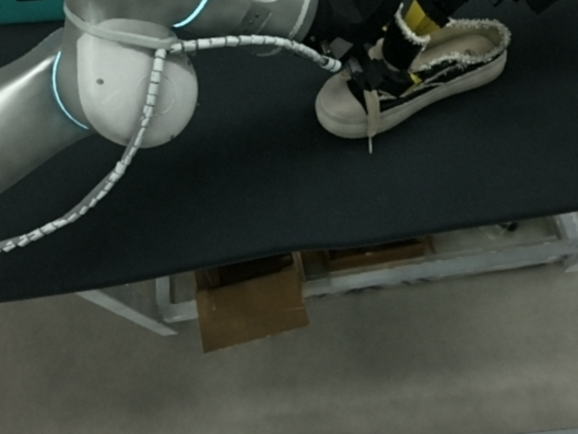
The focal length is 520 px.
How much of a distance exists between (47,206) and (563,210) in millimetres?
665

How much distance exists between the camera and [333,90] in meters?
0.65

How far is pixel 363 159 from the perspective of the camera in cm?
66.9

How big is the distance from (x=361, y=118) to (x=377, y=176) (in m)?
0.08

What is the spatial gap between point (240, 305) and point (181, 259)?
49.9 cm

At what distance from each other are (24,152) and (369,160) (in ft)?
1.31

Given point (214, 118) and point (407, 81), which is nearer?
point (407, 81)

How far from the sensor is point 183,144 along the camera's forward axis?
2.364 ft

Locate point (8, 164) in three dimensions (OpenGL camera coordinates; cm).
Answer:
(-24.0, 4.6, -44.2)

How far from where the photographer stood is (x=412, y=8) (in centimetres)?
56.5

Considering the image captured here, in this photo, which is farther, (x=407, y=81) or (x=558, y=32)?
(x=558, y=32)

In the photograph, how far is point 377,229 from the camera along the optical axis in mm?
631

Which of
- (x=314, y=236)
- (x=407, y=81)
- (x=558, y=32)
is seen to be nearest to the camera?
(x=407, y=81)

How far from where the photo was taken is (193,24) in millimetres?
421

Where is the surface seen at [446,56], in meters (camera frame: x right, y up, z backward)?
(0.182, 0.187, -0.586)

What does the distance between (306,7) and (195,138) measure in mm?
316

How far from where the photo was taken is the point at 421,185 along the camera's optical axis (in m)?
0.64

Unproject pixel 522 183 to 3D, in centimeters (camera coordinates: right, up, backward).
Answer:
(28.3, 4.2, -62.4)

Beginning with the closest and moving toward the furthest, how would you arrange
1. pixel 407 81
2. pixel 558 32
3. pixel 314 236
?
1. pixel 407 81
2. pixel 314 236
3. pixel 558 32

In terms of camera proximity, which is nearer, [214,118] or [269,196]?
[269,196]

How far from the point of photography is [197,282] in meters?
1.19

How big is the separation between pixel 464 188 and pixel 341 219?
0.15 metres

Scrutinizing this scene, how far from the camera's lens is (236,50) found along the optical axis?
2.530 ft
